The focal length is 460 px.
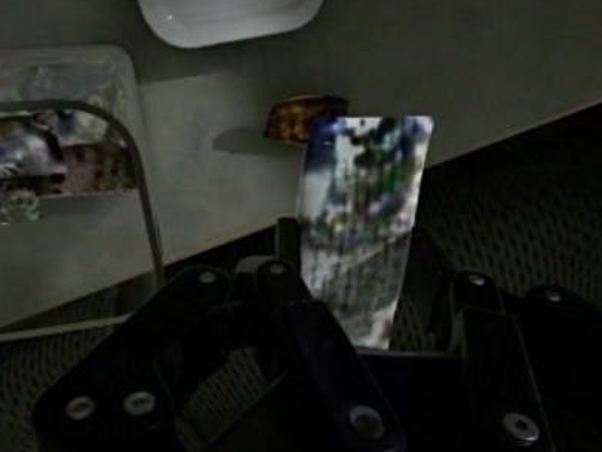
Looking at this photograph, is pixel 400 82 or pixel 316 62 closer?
pixel 316 62

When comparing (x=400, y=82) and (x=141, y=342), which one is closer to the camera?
(x=141, y=342)

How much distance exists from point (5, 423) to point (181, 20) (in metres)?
0.50

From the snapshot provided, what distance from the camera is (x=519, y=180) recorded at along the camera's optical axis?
18.97 inches

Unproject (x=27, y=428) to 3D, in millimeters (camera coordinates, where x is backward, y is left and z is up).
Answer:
(-516, 322, -237)

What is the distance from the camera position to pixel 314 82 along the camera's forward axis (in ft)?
1.08

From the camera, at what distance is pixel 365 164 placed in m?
0.16

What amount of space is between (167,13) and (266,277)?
203 mm

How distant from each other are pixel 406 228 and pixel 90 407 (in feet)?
0.39

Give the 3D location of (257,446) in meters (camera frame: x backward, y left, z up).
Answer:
(-0.074, 0.007, -0.036)

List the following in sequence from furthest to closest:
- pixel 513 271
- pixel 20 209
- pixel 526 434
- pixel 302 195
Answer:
pixel 513 271 → pixel 20 209 → pixel 302 195 → pixel 526 434

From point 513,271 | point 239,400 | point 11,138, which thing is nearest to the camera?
point 11,138

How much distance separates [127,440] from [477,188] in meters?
0.47

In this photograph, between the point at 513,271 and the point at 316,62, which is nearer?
the point at 316,62

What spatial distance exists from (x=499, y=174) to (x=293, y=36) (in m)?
0.28

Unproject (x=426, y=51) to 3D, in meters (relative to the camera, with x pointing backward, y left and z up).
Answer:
(-0.338, -0.089, 0.124)

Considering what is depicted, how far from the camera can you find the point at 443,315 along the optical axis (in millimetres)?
135

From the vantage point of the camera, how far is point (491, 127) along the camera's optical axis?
0.38 meters

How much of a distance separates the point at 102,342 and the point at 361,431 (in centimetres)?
5.4

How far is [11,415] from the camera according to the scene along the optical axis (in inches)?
19.73

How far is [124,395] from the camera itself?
0.08 m

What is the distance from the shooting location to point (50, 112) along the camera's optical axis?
10.24 inches

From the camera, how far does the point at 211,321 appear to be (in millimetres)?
116
